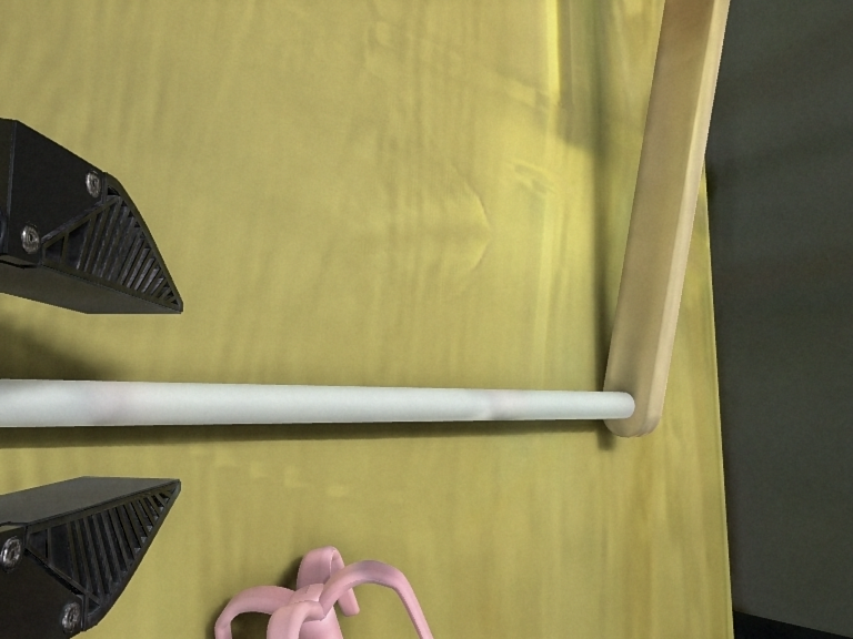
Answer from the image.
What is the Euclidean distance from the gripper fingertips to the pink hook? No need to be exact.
8 centimeters
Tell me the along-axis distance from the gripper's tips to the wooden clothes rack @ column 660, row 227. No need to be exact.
15 centimeters
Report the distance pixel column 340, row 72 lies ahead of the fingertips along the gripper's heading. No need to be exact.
8 centimeters
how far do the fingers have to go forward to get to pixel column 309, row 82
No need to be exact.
7 centimeters
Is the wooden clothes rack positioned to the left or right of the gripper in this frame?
right
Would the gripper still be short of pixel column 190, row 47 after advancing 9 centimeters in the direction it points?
no
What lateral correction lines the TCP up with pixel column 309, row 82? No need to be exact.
right: 3 centimeters
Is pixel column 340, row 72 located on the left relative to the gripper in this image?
no
